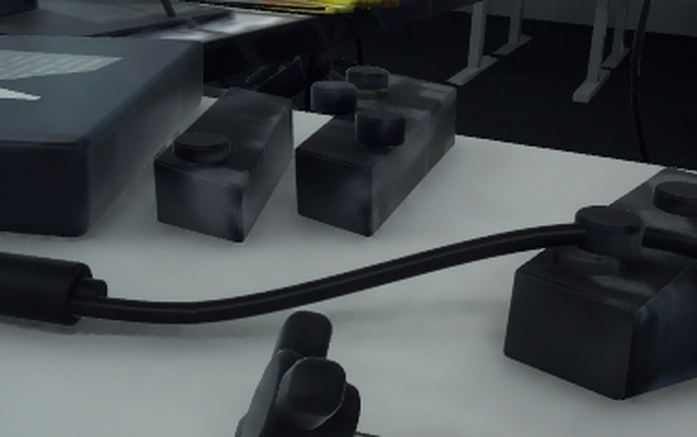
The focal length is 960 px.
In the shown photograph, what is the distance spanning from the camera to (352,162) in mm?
314

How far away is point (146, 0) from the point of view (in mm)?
753

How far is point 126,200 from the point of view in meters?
0.344

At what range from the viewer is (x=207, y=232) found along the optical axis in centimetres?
31.3

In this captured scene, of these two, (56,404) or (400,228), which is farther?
(400,228)

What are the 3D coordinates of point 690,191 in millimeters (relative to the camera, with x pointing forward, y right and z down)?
(291, 105, -8)

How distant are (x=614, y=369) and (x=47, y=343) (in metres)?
0.139

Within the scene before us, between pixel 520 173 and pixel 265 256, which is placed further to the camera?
pixel 520 173

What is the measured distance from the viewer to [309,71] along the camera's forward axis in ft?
2.803

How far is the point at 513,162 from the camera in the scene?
16.36 inches

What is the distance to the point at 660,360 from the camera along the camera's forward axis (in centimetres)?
22.8

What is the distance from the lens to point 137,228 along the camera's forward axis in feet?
1.045

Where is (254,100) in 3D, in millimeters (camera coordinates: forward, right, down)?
(387, -38, -47)

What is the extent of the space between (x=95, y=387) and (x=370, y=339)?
2.78 inches

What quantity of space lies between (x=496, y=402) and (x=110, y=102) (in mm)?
189

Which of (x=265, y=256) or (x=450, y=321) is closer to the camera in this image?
(x=450, y=321)

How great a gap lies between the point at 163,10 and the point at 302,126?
0.312m

